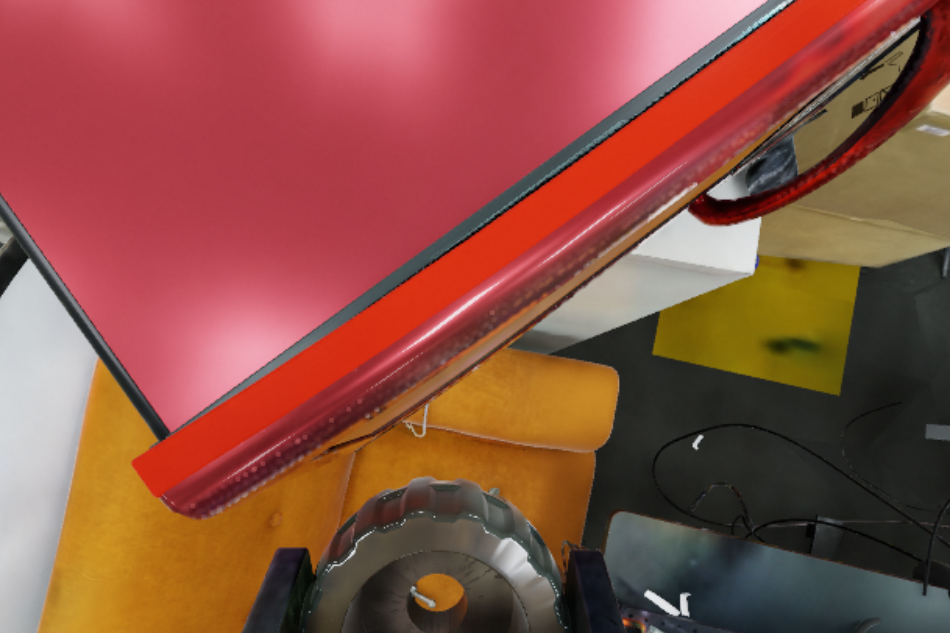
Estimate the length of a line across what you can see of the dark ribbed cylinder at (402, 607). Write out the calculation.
Actual span ≈ 5.6 cm
Opposite edges: (302, 607), (567, 607)
Span in the image = 567 − 302 = 265 px
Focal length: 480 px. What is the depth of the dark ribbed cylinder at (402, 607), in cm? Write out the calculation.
Depth = focal length × actual span / span in the image = 480 × 5.6 / 265 = 10.1 cm
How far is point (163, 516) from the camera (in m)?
0.688
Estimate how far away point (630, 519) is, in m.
0.757
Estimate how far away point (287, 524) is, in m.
0.868
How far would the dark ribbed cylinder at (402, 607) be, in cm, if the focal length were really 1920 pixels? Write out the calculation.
Depth = focal length × actual span / span in the image = 1920 × 5.6 / 265 = 40.6 cm
